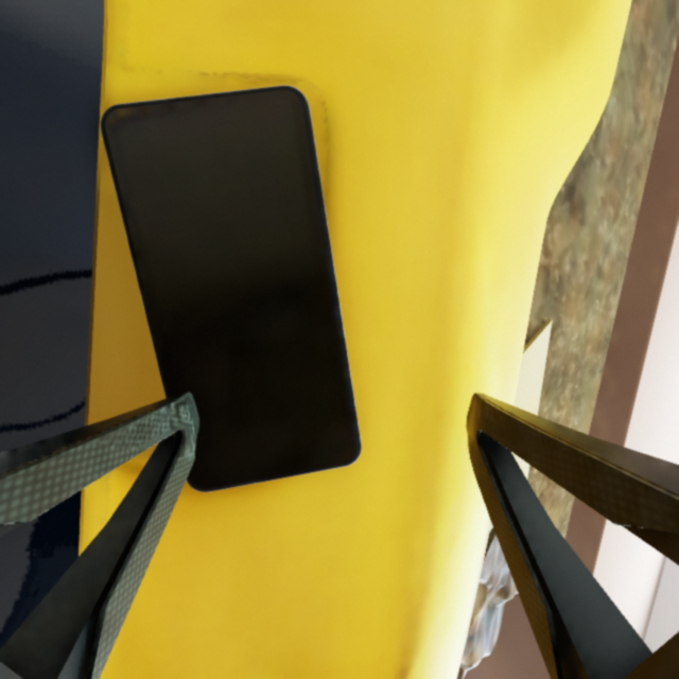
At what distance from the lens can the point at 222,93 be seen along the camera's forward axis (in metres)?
0.102

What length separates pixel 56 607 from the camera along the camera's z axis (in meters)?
0.056

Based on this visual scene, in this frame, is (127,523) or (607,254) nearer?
(127,523)

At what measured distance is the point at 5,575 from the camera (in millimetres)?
108

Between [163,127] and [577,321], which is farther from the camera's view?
[577,321]

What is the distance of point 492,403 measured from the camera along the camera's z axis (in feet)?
0.255

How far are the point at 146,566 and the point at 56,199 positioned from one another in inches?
4.97

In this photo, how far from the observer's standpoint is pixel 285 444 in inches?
4.67

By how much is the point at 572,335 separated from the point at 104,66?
17.11 inches

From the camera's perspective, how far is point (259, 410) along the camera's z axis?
11.6cm

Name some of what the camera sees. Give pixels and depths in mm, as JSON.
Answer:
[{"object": "black phone", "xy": [218, 254], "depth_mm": 108}]

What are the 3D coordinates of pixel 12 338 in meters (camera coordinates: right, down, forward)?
(-0.121, 0.000, 0.099)

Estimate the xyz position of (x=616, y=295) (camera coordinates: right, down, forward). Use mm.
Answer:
(372, -59, 359)

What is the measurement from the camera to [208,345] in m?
0.112

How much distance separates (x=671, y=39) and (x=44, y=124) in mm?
623

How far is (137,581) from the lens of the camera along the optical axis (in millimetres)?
64

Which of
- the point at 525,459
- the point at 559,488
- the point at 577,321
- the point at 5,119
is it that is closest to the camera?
the point at 525,459

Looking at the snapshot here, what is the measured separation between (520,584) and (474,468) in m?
0.026
